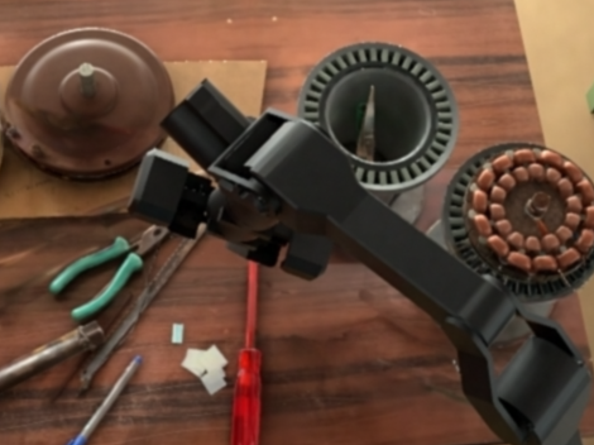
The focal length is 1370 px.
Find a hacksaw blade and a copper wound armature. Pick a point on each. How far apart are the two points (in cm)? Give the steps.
Hacksaw blade: at (180, 252), depth: about 142.3 cm
Copper wound armature: at (504, 223), depth: about 124.4 cm
Offset across the image: about 30.9 cm
Depth offset = 142.3 - 124.4 = 17.9 cm
Distance = sqrt(offset across the image^2 + depth offset^2) = sqrt(30.9^2 + 17.9^2) = 35.7 cm
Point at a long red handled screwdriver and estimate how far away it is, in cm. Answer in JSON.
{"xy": [245, 443], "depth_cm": 132.1}
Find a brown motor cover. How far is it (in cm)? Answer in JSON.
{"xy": [103, 87], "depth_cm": 143.8}
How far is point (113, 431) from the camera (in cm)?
134.2
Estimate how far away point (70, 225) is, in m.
1.43
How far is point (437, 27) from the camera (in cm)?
156.3
